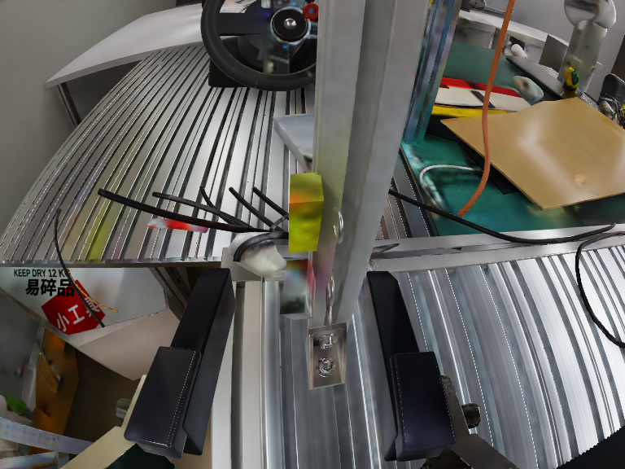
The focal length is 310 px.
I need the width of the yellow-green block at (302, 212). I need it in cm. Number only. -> 1.1
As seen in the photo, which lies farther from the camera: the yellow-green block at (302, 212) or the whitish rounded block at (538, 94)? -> whitish rounded block
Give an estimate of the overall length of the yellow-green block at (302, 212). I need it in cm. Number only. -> 3.2
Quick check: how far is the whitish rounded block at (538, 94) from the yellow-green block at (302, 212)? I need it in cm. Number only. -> 91.2
